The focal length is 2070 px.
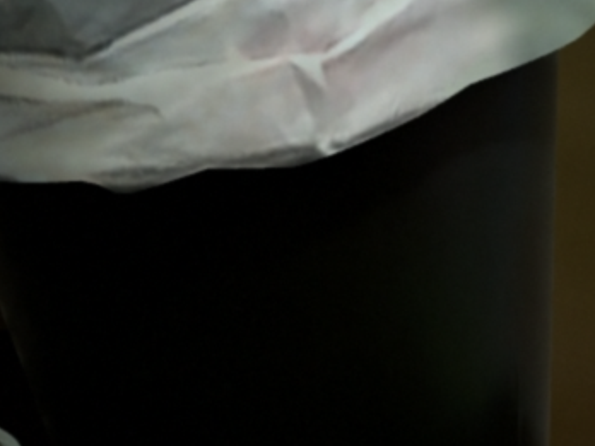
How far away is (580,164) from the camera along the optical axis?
119.3 cm

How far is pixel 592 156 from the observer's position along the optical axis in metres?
1.193

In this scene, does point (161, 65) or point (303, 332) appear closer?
point (161, 65)

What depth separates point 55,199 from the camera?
694 mm

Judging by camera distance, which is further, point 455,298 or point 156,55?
point 455,298

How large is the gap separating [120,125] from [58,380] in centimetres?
13.3

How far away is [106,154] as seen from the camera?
65.4 centimetres

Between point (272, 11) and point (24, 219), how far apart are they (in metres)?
0.132

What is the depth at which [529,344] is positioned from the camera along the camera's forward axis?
2.485 ft

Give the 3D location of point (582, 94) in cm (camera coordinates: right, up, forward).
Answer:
(16.3, 7.4, 118.2)

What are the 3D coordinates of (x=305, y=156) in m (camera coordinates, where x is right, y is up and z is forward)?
(0.002, 0.021, 0.651)

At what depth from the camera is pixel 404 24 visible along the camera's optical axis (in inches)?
25.39

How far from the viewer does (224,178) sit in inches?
26.41

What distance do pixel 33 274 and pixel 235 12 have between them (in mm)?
143

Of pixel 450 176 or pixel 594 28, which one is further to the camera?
pixel 594 28

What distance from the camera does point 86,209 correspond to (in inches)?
27.12

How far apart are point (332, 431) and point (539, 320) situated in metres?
0.099

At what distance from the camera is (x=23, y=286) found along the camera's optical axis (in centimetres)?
73.2

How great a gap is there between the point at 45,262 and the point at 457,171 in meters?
0.145

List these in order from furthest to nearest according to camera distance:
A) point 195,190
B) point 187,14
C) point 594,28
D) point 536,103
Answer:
point 594,28, point 536,103, point 195,190, point 187,14

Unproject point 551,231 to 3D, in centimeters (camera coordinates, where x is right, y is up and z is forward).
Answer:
(9.5, -0.3, 76.9)

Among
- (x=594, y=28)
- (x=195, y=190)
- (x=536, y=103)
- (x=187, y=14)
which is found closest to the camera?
(x=187, y=14)

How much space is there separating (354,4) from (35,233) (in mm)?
147
